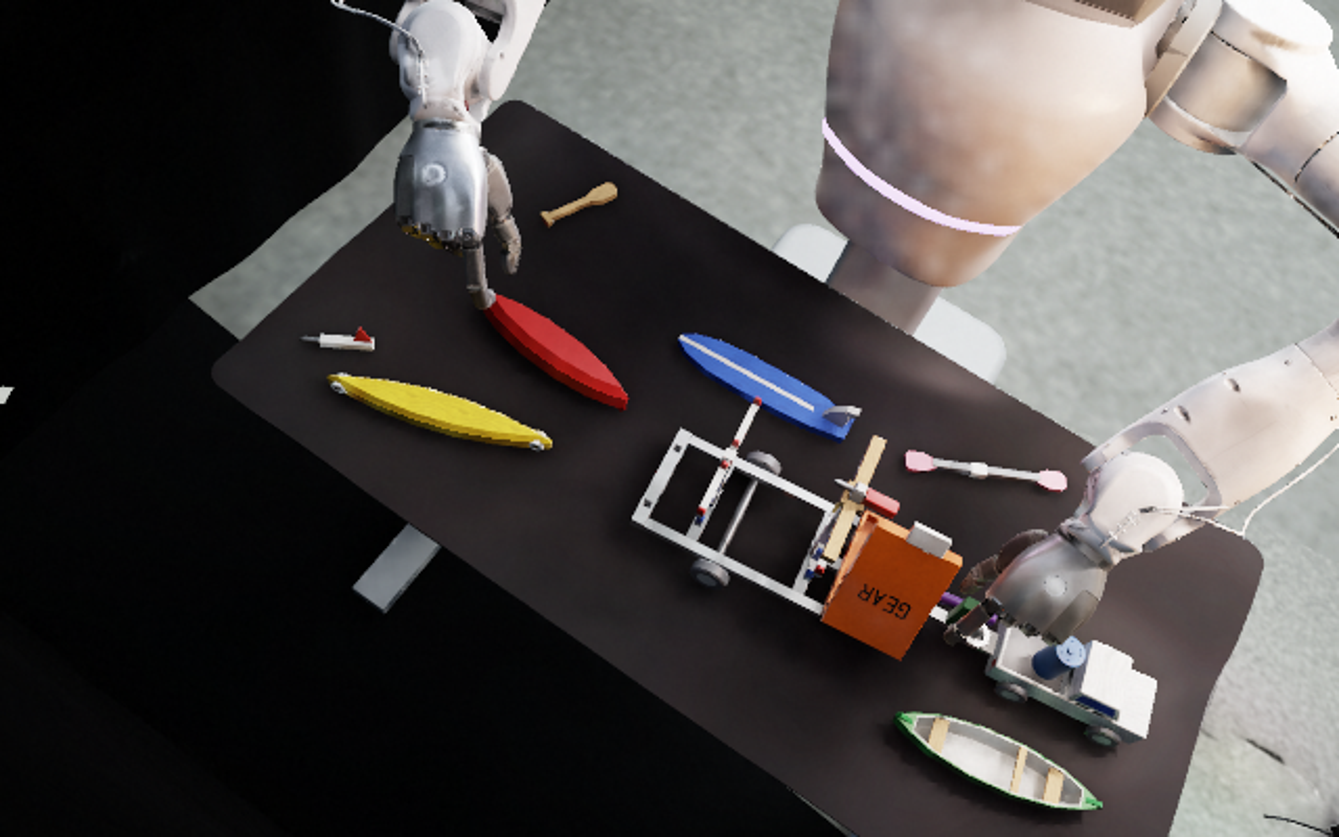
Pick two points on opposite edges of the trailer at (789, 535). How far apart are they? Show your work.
True size ≈ 35.2 cm
Endpoints: (669, 446), (918, 631)
Size in the image = √((918 - 669)² + (631 - 446)²) = 310 px
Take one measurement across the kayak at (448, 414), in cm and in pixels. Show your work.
True size ≈ 26.9 cm
Endpoints: (328, 379), (549, 444)
Size in the image = √((549 - 328)² + (444 - 379)²) = 230 px
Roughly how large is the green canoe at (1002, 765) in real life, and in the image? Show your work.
True size ≈ 23.5 cm
Endpoints: (893, 715), (1099, 809)
Size in the image = √((1099 - 893)² + (809 - 715)²) = 226 px
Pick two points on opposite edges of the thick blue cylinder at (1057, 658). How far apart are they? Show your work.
True size ≈ 6.3 cm
Endpoints: (1033, 671), (1082, 646)
Size in the image = √((1082 - 1033)² + (671 - 646)²) = 55 px
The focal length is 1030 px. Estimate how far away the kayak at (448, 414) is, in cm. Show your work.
Distance from the camera = focal length × true size / size in the image = 1030 × 26.9 / 230 = 120.5 cm
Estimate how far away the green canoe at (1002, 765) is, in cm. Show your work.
Distance from the camera = focal length × true size / size in the image = 1030 × 23.5 / 226 = 107.1 cm
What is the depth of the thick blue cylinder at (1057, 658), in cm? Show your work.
Distance from the camera = focal length × true size / size in the image = 1030 × 6.3 / 55 = 118.0 cm
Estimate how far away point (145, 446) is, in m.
1.926
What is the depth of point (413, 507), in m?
1.166
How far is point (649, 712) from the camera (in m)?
1.830
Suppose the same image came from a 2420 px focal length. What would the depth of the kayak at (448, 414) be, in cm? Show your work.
Distance from the camera = focal length × true size / size in the image = 2420 × 26.9 / 230 = 283.0 cm
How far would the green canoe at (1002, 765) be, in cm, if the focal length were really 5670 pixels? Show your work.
Distance from the camera = focal length × true size / size in the image = 5670 × 23.5 / 226 = 589.6 cm
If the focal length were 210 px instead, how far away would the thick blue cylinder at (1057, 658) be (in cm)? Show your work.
Distance from the camera = focal length × true size / size in the image = 210 × 6.3 / 55 = 24.1 cm
